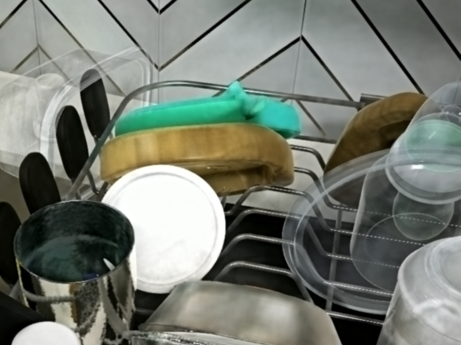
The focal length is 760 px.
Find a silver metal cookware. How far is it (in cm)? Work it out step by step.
Location: (223, 300)
Opposite edges: (163, 301), (339, 339)
Span in the image = √((339 - 163)² + (339 - 301)²) = 180 px
Physical span ≈ 9.9 cm
Depth = focal length · physical span / span in the image = 760 · 9.9 / 180 = 41.8 cm
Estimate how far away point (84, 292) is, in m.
0.405
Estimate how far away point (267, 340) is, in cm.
38.9
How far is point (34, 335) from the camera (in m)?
0.250
